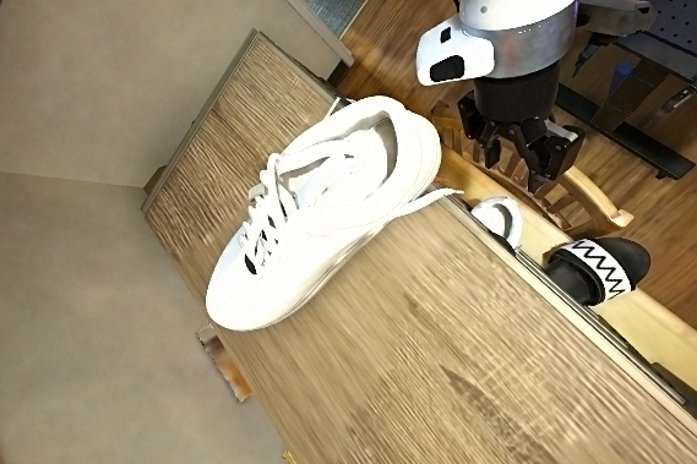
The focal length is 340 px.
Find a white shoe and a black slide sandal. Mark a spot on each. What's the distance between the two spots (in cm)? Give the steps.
White shoe: at (364, 178), depth ~ 31.4 cm
Black slide sandal: at (605, 277), depth ~ 69.0 cm
Gap in the image plane ~ 54.9 cm
Depth gap = 69.0 - 31.4 = 37.6 cm
Distance = sqrt(gap in the image plane**2 + depth gap**2) = sqrt(54.9**2 + 37.6**2) = 66.5 cm
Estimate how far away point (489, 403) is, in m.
0.283
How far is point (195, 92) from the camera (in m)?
1.366
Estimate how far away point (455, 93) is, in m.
1.630
